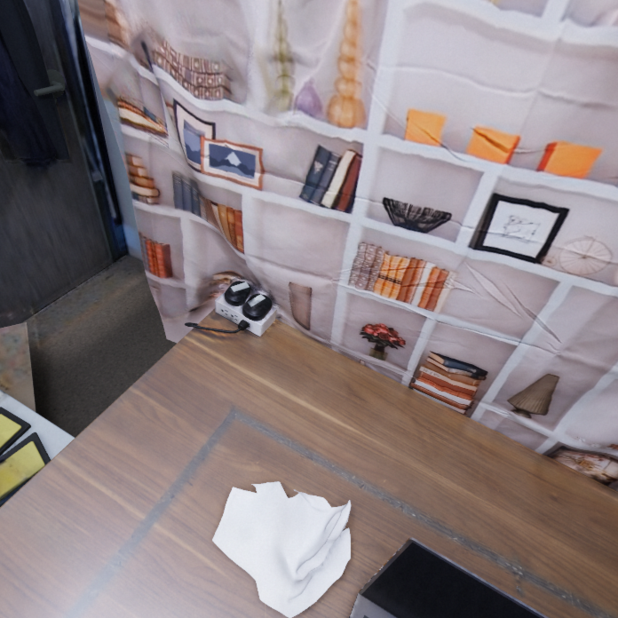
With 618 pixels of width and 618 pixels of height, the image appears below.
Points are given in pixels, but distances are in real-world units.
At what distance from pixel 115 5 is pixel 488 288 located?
29.92 inches

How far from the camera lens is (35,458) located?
1.220 meters

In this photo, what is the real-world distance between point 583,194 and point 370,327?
1.476 feet

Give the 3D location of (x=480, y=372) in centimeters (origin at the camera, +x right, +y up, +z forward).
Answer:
(35.7, -13.2, 81.1)

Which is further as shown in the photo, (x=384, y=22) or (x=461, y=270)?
(x=461, y=270)

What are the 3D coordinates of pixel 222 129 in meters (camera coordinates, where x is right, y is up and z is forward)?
(-0.149, 0.311, 0.694)

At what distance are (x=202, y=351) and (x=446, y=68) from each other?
0.725 metres

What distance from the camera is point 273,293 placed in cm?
100.9

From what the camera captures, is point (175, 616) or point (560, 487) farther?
point (560, 487)

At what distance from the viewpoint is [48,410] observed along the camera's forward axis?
65.65 inches

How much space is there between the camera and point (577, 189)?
1.777 ft

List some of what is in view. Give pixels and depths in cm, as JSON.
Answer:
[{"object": "white cloth", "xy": [291, 542], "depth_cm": 63.0}, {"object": "power strip", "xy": [257, 310], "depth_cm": 95.6}]

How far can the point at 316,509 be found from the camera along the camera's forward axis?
0.659m

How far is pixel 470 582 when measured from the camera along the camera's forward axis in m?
0.477

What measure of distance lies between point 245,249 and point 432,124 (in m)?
0.441

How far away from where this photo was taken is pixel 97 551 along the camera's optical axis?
63.5 centimetres

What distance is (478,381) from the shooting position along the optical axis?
2.722ft

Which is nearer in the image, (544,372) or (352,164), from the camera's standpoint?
(352,164)
